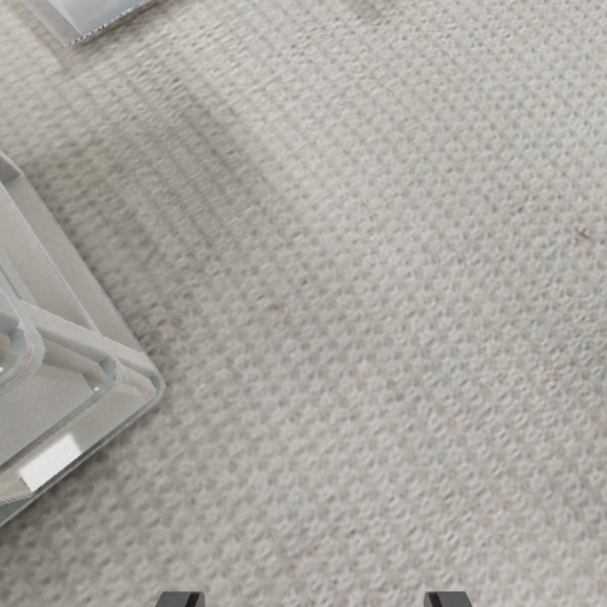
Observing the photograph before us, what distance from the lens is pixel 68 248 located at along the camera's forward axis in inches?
10.99

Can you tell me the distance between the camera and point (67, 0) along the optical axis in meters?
0.285

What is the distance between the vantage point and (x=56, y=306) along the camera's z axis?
0.209 m

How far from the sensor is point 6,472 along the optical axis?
0.200m

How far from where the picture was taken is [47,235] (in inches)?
11.07

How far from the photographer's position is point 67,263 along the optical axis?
0.910 feet

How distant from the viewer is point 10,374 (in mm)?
141

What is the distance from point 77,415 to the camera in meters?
0.201

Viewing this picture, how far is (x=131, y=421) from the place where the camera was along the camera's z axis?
261 mm
